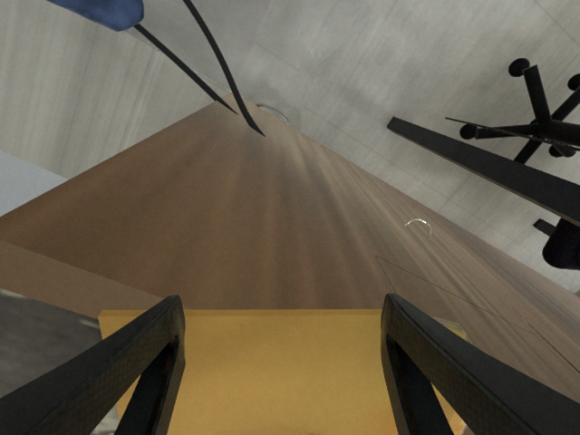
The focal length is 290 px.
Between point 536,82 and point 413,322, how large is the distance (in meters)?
1.150

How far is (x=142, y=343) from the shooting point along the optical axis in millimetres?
67

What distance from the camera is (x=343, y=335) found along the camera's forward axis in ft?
0.404

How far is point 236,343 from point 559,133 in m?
1.123

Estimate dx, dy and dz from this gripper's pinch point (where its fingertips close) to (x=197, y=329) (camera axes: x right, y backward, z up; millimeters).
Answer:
(-35, -23, -15)

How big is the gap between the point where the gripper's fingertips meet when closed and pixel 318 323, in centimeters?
3.2

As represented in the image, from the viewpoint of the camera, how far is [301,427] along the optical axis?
153 mm

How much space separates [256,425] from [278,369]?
0.045 m

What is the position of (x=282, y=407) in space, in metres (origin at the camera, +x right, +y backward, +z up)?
(-0.004, -0.144, -0.094)

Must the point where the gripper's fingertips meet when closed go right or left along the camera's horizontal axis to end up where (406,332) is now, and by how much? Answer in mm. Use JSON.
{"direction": "right", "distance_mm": 33}

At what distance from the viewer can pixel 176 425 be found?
14.6cm

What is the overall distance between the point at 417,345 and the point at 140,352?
0.212 ft

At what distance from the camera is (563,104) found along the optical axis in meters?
0.906

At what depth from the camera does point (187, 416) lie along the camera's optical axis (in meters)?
0.143

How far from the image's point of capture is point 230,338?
0.120m

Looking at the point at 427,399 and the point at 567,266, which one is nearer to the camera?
the point at 427,399

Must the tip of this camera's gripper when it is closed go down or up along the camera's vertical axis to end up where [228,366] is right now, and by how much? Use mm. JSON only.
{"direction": "down", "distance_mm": 35}

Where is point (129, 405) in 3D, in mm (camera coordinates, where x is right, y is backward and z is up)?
(-42, -76, -49)

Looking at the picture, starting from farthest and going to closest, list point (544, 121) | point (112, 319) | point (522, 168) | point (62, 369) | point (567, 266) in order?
point (544, 121) → point (567, 266) → point (522, 168) → point (112, 319) → point (62, 369)

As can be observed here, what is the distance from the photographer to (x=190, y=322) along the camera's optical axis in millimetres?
115

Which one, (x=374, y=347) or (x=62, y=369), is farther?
(x=374, y=347)

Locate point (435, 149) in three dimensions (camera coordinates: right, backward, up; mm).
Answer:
(351, -700, 165)

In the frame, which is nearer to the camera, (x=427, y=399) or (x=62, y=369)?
(x=62, y=369)

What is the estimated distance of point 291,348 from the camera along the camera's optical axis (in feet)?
0.410

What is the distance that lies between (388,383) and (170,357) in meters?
0.065

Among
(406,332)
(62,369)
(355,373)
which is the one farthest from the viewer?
(355,373)
